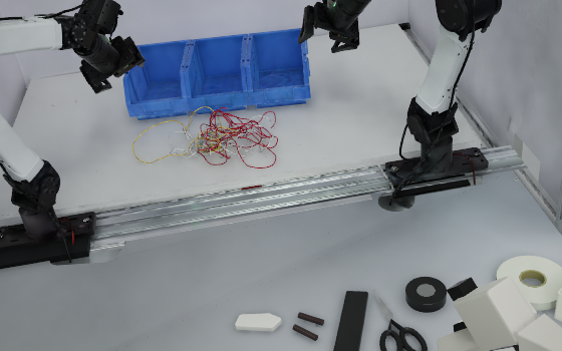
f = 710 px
Prompt: What distance separates the black rectangular block @ [351, 338] from the camera?
[a] 2.0 metres [b] 0.6 metres [c] 1.1 metres
Response: c

Prompt: From where the camera sits, does the point at [552, 93] lie nearer than the blue bin @ [287, 76]?
[a] No [b] Yes
Response: b

Prompt: From where this photo was taken, how far away is the point at [34, 300]?
[a] 1.3 metres [b] 0.8 metres
Response: a

Prompt: quick check: the point at [308, 291] or the point at [333, 169] closer to cam?
[a] the point at [333, 169] [b] the point at [308, 291]
Response: b

Prompt: How far is the point at [552, 93] away from the black rectangular block @ [351, 338]?
[a] 0.3 metres [b] 0.4 metres [c] 0.2 metres [d] 0.6 metres
Response: d

